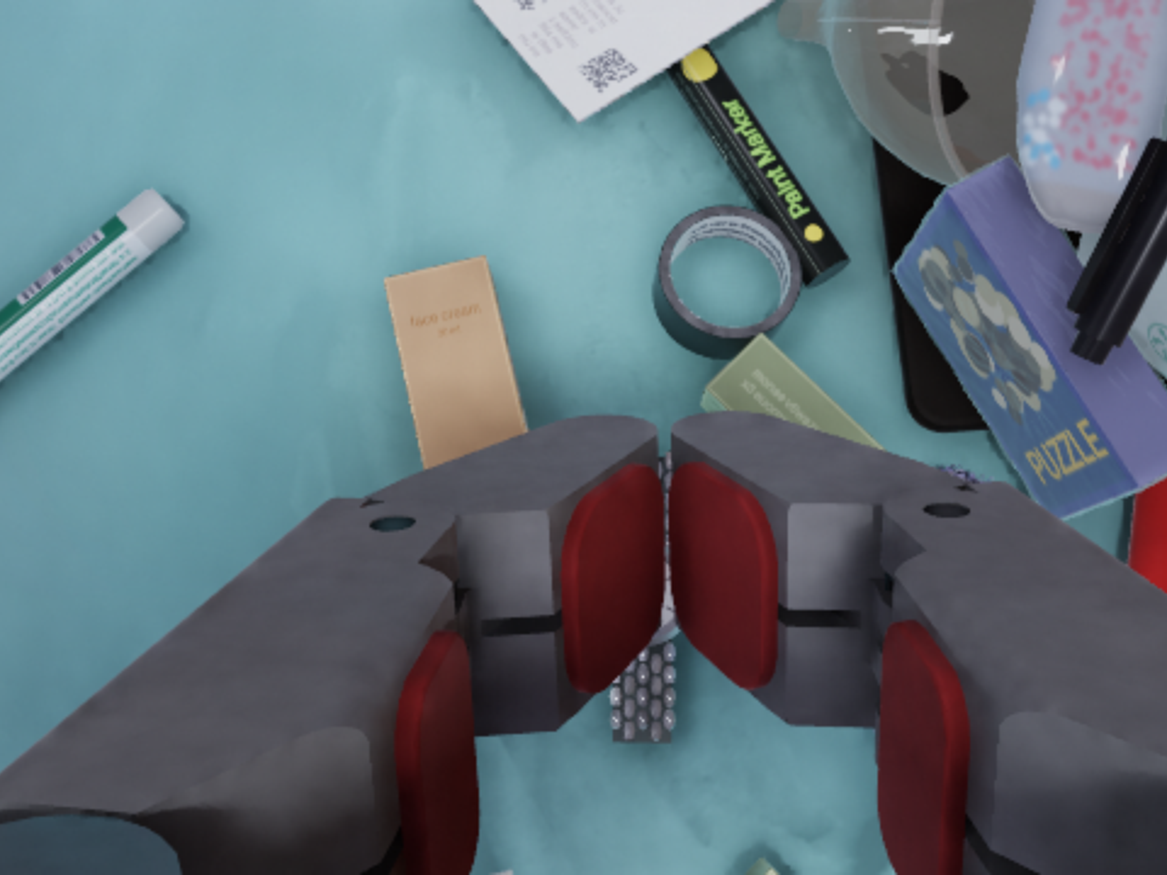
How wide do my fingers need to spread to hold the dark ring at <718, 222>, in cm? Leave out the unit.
3.8
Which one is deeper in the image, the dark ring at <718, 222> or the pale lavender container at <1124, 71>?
dark ring
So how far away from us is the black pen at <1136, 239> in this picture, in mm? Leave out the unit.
257
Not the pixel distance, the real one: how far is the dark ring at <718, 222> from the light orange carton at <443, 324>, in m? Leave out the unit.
0.080
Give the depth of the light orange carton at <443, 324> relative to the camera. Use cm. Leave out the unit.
32.3
